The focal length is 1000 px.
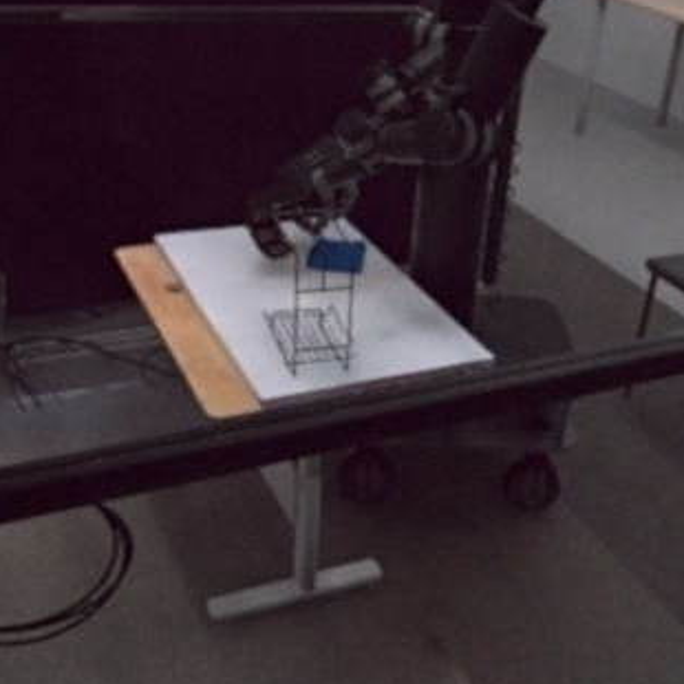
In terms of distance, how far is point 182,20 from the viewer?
2831 mm

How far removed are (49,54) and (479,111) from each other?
5.480 ft

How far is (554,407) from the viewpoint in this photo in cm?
252.0

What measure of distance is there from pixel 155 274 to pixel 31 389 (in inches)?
34.19

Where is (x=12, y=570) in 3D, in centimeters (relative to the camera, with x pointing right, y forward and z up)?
(-76.6, 228.9, -53.1)

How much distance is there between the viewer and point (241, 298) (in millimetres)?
2196

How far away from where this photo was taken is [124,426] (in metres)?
2.828

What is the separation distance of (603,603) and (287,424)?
1.515m

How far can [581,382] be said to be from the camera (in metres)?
1.175

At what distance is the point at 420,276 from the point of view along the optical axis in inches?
94.35

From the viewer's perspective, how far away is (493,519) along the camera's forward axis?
8.316 ft

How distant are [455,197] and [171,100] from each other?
4.382ft

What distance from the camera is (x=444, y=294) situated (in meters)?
2.386

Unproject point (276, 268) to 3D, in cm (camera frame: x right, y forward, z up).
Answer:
(-15.3, 234.6, 17.1)

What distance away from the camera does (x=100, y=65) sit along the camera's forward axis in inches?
121.75

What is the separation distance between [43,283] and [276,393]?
64.74 inches

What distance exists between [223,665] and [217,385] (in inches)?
24.25

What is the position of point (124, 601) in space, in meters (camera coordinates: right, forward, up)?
(-0.490, 2.217, -0.585)
